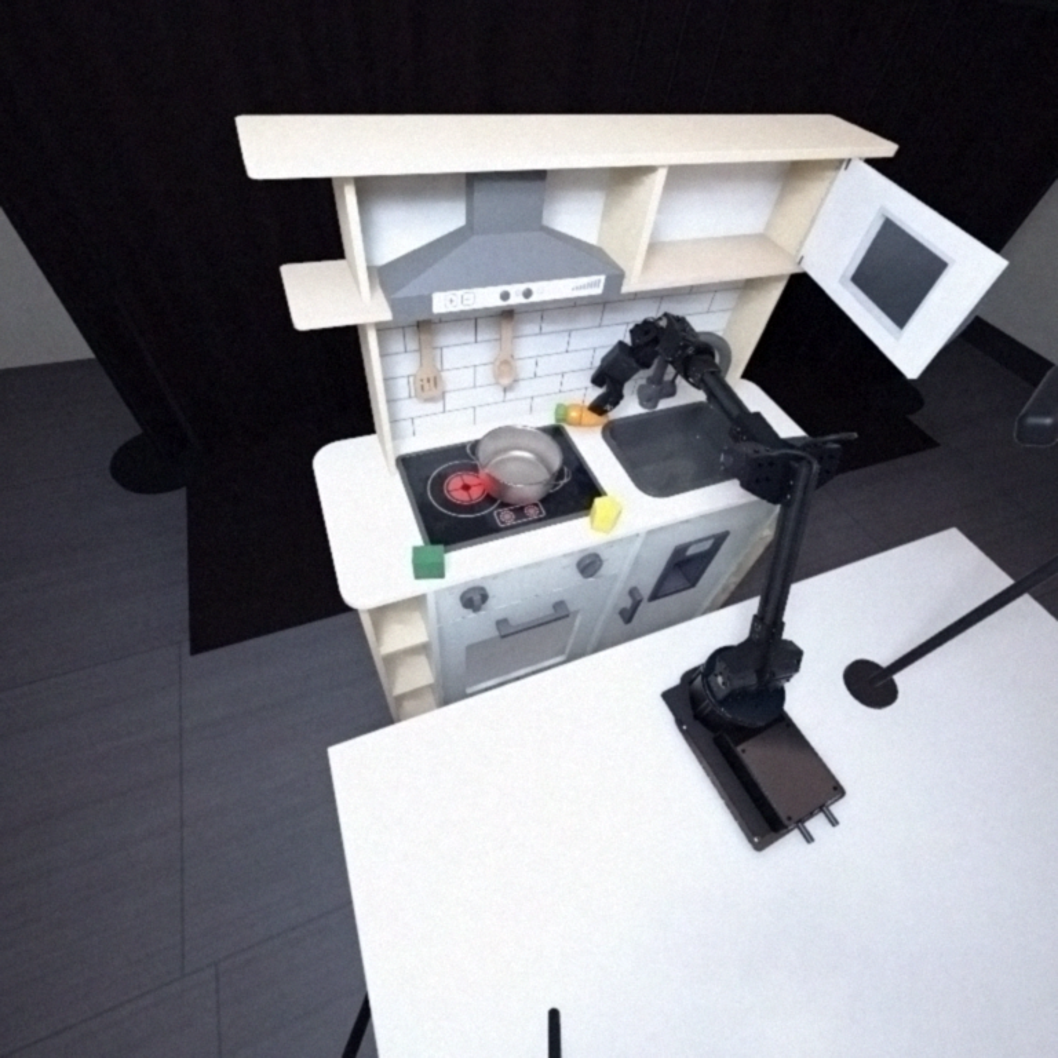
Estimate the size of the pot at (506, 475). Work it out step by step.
Real size ≈ 12.4 cm
Edges: (480, 482), (557, 443)
Apparent size = √((557 − 480)² + (482 − 443)²) = 86 px
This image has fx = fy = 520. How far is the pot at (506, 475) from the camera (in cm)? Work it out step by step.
Depth = focal length × real size / apparent size = 520 × 12.4 / 86 = 75.0 cm
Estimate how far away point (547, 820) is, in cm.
60.6
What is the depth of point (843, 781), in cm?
66.5
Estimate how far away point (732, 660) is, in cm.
59.4
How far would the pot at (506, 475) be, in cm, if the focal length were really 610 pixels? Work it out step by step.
Depth = focal length × real size / apparent size = 610 × 12.4 / 86 = 88.0 cm
